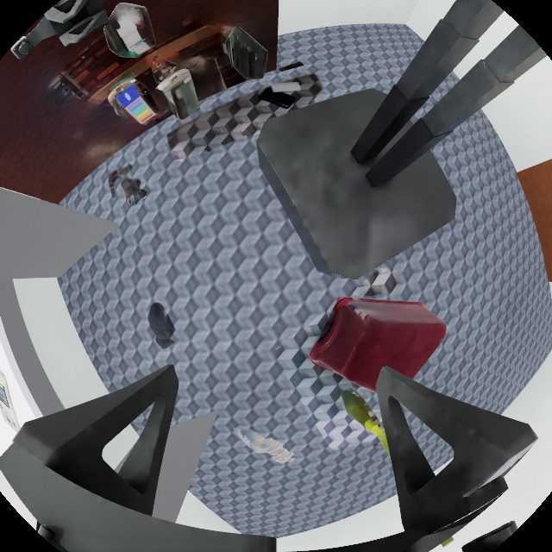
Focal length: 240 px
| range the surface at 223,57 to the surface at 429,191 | 38.4in. |
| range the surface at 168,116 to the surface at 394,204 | 42.4in. |
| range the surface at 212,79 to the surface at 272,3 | 17.4in. |
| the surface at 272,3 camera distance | 19.1in. |
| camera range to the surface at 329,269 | 28.2in. |
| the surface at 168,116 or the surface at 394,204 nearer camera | The surface at 394,204. |
